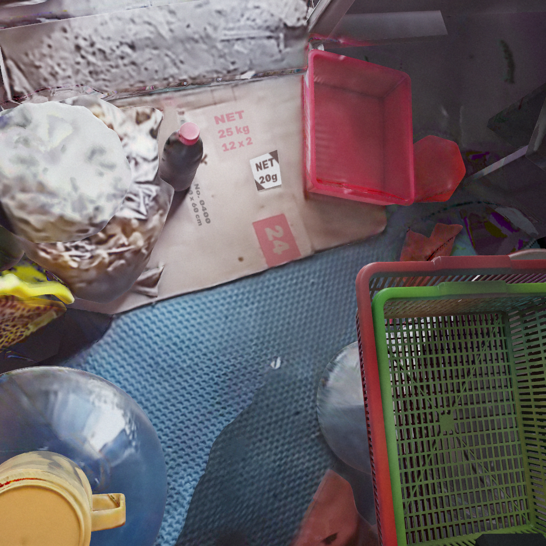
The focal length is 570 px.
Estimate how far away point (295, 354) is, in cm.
107.2
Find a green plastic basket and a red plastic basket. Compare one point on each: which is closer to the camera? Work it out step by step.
Green plastic basket: at (481, 290), depth ≈ 59.9 cm
Red plastic basket: at (356, 154), depth ≈ 120.3 cm
Compare the depths: 59.9 < 120.3
Closer: green plastic basket
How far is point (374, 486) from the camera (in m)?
0.615
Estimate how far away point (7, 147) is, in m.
0.771
